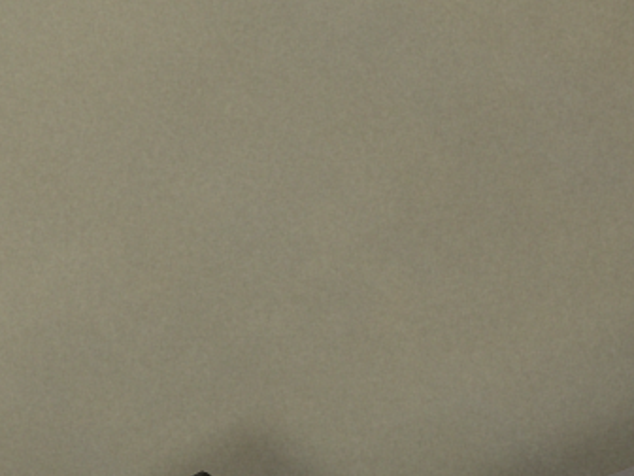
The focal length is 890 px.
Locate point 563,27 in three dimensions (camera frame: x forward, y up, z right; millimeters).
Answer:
(489, 111, 130)

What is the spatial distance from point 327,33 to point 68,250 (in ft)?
0.819

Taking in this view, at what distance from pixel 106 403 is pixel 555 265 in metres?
0.365

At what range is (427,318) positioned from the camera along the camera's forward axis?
599 mm

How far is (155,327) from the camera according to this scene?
651mm

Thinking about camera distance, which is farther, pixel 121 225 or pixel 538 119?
pixel 121 225

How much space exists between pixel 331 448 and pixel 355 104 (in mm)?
279

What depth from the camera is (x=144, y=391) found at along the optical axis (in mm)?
686

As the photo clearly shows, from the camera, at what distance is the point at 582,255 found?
1.816 feet

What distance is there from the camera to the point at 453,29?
501 mm

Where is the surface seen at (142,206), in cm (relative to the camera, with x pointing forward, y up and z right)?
(60.0, 2.1, -11.8)

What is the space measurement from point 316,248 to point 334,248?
0.013 meters

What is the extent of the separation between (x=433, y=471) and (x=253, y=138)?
29.1 centimetres

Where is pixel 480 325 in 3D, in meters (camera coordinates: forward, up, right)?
(0.594, -0.059, 0.108)

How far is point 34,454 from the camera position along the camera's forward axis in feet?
2.462

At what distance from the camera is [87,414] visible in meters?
0.712

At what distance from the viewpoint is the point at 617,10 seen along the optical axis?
480 millimetres

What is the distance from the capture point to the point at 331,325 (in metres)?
0.618

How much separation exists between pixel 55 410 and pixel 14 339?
0.243 ft
